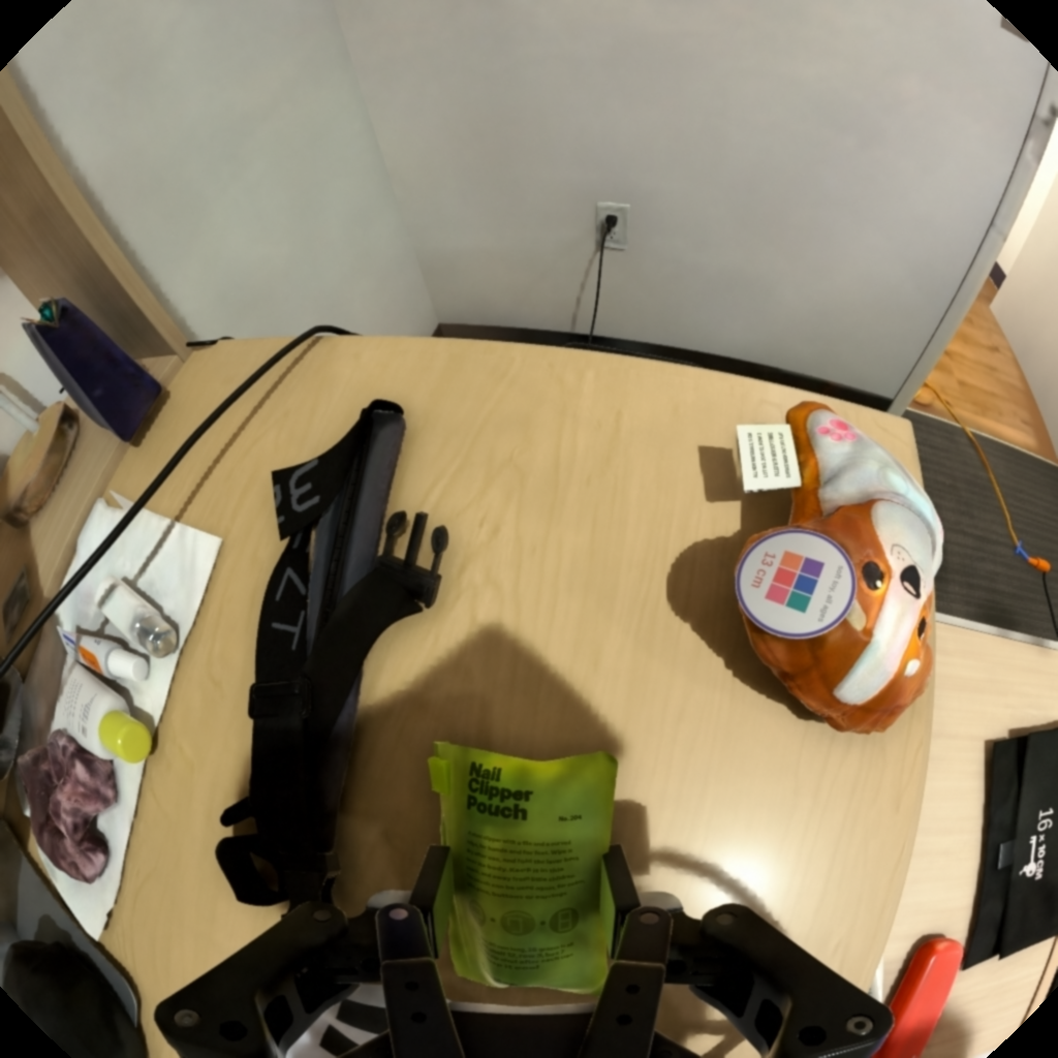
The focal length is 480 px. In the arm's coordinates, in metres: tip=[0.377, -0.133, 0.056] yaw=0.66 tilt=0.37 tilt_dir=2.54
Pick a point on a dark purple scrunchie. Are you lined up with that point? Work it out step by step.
Dark purple scrunchie: at (70, 781)
Spot straight below the gripper: (534, 850)
Offset right in the image ≈ -0.269 m
Offset up in the image ≈ -0.018 m (as if seen from straight overhead; perspective puts the point's pixel above the landing spot)
Image right, in the arm's axes = (cos(yaw), sin(yaw)) = (cos(0.66), sin(0.66)) = (0.790, 0.613)
Image up, in the arm's axes = (-sin(yaw), cos(yaw)) = (-0.613, 0.790)
Move = offset right × image right + offset up × image up = -0.269 × (0.790, 0.613) + (-0.018) × (-0.613, 0.790) = (-0.201, -0.179) m
Target = tip + move = (0.377, -0.133) + (-0.201, -0.179) = (0.176, -0.312) m
Distance to move = √((-0.201)² + (-0.179)²) = 0.269 m
Lined up (within 0.02 m)? 0.269 ≥ 0.02, so no
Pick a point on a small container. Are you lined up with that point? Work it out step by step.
Small container: at (98, 717)
Spot straight below the gripper: (534, 850)
Offset right in the image ≈ -0.234 m
Offset up in the image ≈ 0.027 m
Image right, in the arm's axes = (cos(yaw), sin(yaw)) = (cos(0.66), sin(0.66)) = (0.790, 0.613)
Image up, in the arm's axes = (-sin(yaw), cos(yaw)) = (-0.613, 0.790)
Move = offset right × image right + offset up × image up = -0.234 × (0.790, 0.613) + 0.027 × (-0.613, 0.790) = (-0.201, -0.122) m
Target = tip + move = (0.377, -0.133) + (-0.201, -0.122) = (0.176, -0.255) m
Distance to move = √((-0.201)² + (-0.122)²) = 0.235 m
Lined up (within 0.02 m)? 0.235 ≥ 0.02, so no
